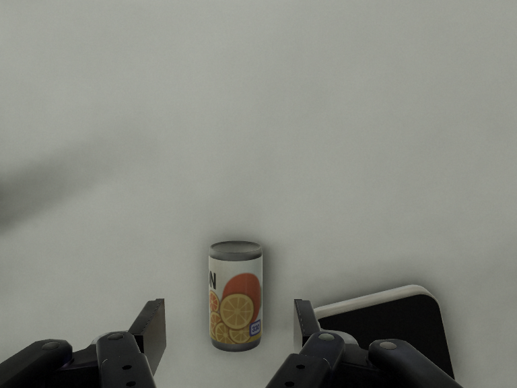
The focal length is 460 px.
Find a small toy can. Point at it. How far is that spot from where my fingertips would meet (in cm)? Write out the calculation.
Where the fingertips would meet: at (230, 319), depth ≈ 19.8 cm
Small toy can: at (238, 298), depth ≈ 22.6 cm
Ahead = object depth − fingertip depth = 22.6 − 19.8 = 2.8 cm
Right of the fingertips ≈ 0.2 cm
Down from the fingertips ≈ -0.3 cm
Total distance = √(ahead² + right² + down²) = √(2.8² + 0.2² + (-0.3)²) = 2.8 cm
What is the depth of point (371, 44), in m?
0.238
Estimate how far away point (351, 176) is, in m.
0.247
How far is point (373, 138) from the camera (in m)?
0.244
